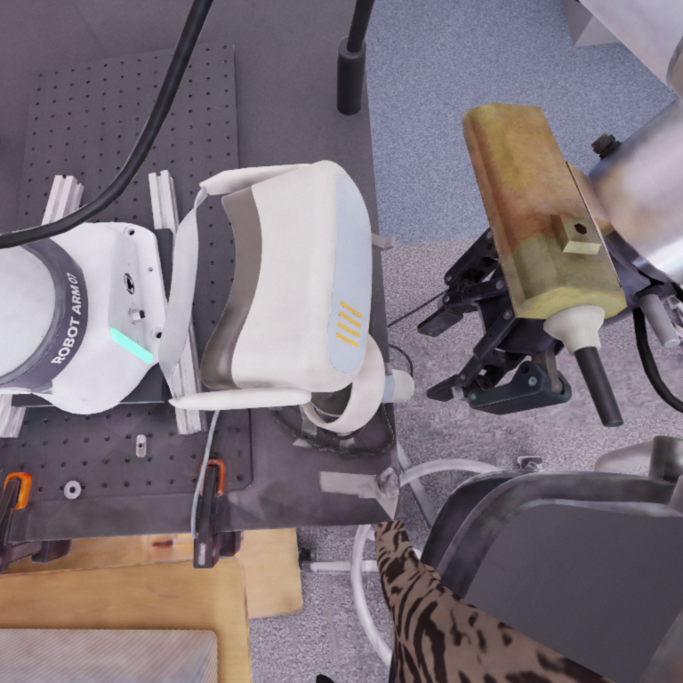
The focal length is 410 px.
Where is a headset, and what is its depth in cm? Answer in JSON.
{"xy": [300, 327], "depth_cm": 24.8}
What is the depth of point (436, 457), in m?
1.210
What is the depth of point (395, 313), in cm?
132.4
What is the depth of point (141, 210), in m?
0.529
